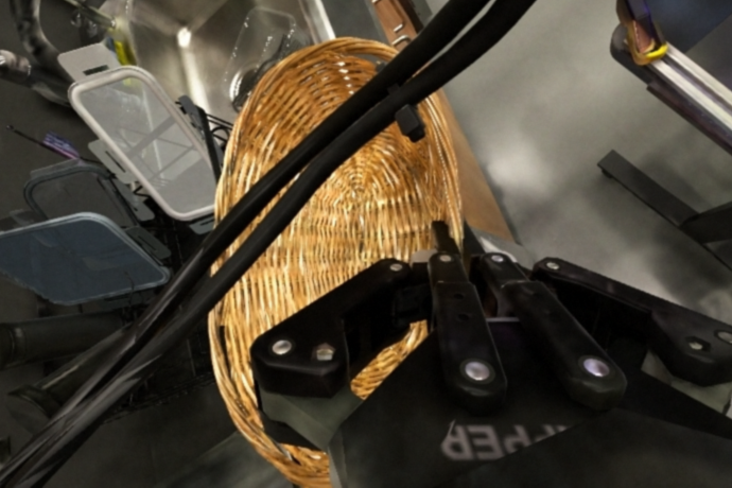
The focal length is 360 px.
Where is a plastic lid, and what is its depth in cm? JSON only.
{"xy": [177, 166], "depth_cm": 43.0}
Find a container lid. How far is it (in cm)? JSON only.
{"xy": [16, 251], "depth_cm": 44.8}
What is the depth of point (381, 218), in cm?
21.8
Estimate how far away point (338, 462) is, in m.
0.066
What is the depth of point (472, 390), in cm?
6.8
